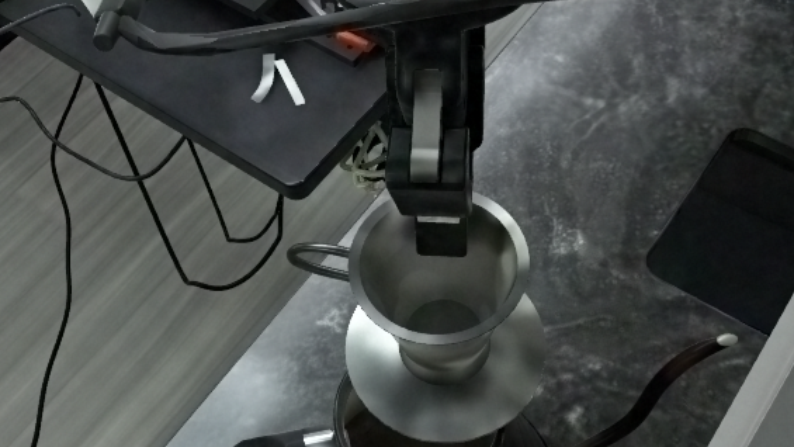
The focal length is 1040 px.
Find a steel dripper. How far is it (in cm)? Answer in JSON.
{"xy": [474, 311], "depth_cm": 47.0}
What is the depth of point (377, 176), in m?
1.024
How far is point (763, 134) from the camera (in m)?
0.742
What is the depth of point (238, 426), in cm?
65.7
